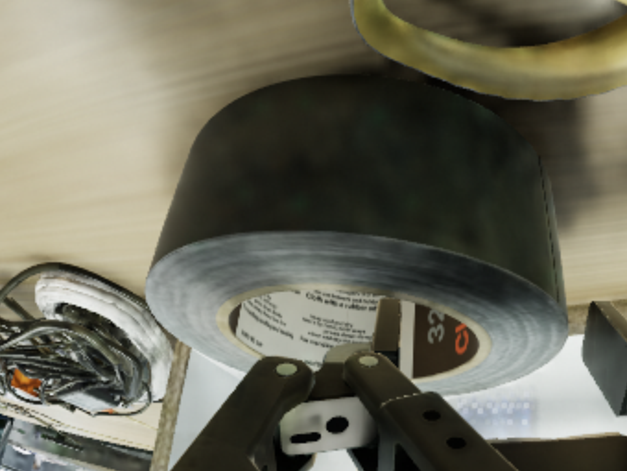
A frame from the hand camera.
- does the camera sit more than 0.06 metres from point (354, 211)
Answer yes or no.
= yes
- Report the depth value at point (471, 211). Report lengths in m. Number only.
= 0.113
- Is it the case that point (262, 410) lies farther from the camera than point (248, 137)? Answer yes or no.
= no
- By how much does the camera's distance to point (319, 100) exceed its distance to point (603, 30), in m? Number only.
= 0.029
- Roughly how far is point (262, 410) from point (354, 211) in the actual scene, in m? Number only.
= 0.044
